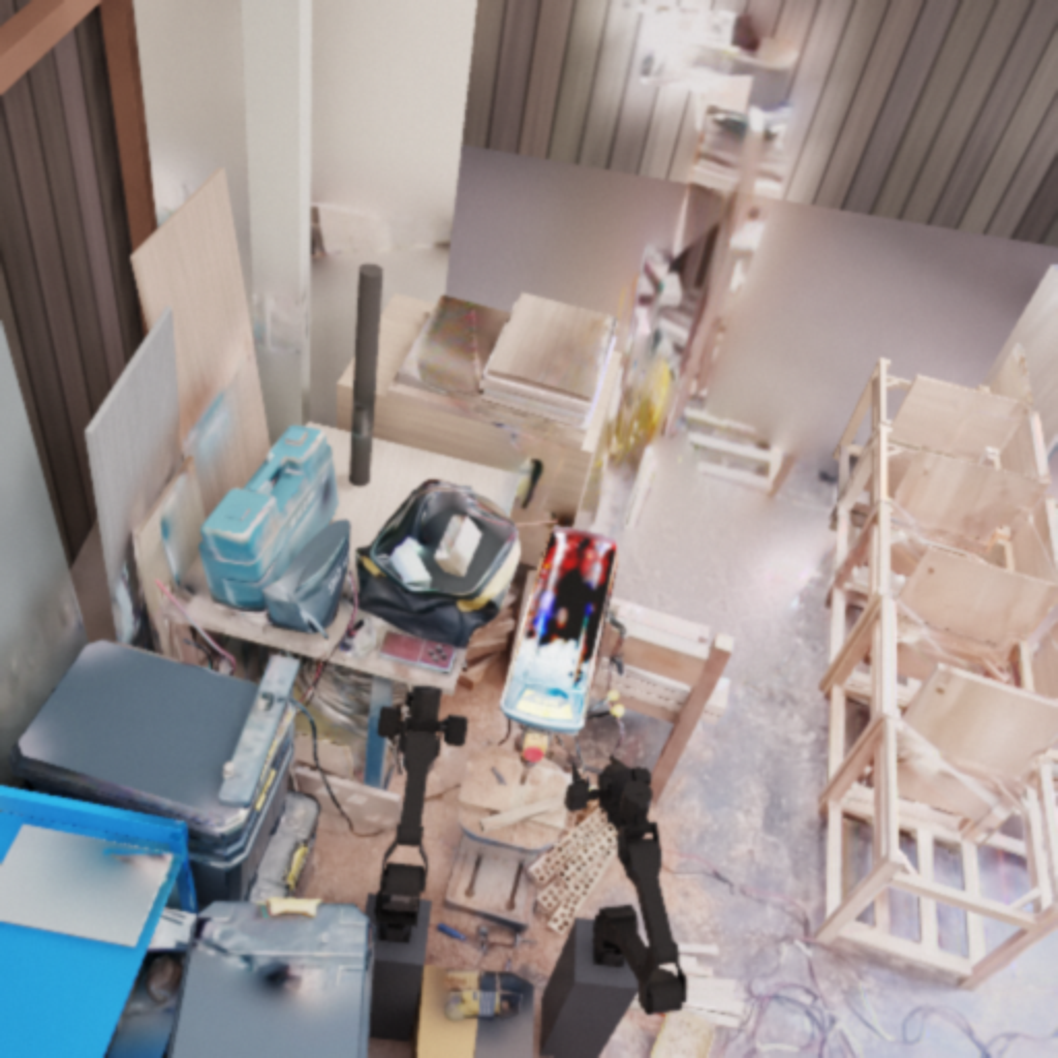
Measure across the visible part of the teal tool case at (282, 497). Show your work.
Physical span: about 48.1 cm
Endpoints: (212, 601), (325, 434)
Apparent span = sqrt((325 - 212)^2 + (601 - 434)^2) = 202 px
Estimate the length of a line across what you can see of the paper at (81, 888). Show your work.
Physical span: about 17.7 cm
Endpoints: (72, 935), (91, 837)
Apparent span = sqrt((91 - 72)^2 + (935 - 837)^2) = 100 px
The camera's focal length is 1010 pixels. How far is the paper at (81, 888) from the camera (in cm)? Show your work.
Depth = focal length * physical span / apparent span = 1010 * 17.7 / 100 = 178.8 cm
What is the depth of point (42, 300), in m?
2.79
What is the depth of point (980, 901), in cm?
247.5
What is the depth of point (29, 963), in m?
1.69
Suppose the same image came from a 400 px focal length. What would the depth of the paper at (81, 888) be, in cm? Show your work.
Depth = focal length * physical span / apparent span = 400 * 17.7 / 100 = 70.8 cm
